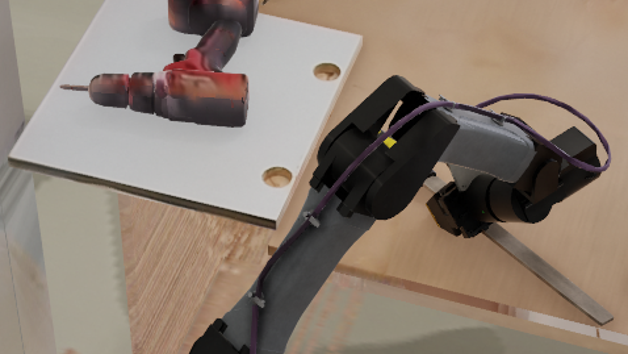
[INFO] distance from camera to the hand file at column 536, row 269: 7.3 ft
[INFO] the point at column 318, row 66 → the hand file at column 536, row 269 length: 1.5 ft
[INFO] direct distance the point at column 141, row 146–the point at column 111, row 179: 0.2 ft
